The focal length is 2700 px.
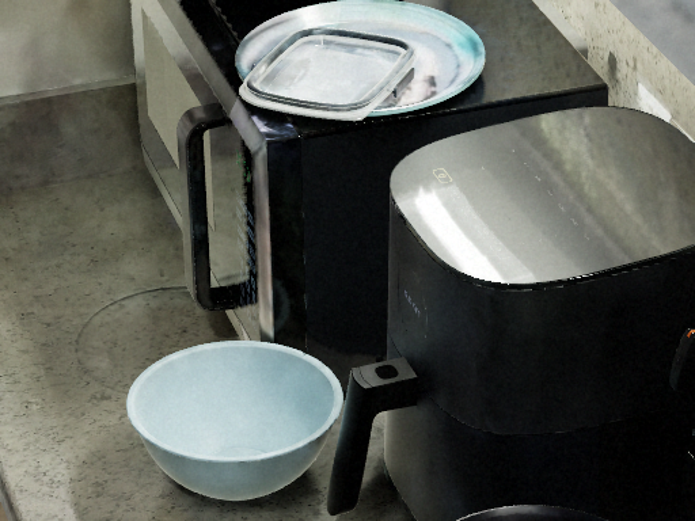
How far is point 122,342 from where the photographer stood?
8.333ft

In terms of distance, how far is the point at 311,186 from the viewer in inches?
91.51

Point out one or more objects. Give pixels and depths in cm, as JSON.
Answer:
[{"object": "clear lid", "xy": [273, 83], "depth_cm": 234.5}, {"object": "small light blue bowl", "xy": [283, 414], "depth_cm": 238.1}]

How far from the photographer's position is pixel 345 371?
2.43 meters

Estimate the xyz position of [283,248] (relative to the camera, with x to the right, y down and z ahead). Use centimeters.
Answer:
(-5.6, -1.0, 234.7)

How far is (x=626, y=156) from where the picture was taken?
2216mm

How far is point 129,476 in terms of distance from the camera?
235.3 cm

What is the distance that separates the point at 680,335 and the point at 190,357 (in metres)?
0.51

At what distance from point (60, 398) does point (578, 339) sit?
577 millimetres

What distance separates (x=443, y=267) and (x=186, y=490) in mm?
369

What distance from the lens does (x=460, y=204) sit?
217.1 centimetres

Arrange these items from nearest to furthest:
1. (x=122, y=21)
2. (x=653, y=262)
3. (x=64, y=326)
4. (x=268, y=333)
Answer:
(x=653, y=262) < (x=268, y=333) < (x=64, y=326) < (x=122, y=21)

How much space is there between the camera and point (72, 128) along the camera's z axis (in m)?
2.78

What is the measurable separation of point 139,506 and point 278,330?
203 mm

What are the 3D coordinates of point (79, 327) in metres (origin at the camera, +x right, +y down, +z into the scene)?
(-0.254, 0.064, 2.563)

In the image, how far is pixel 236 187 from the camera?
2.39 m

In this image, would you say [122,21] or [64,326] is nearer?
[64,326]

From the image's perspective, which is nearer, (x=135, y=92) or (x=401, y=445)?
(x=401, y=445)
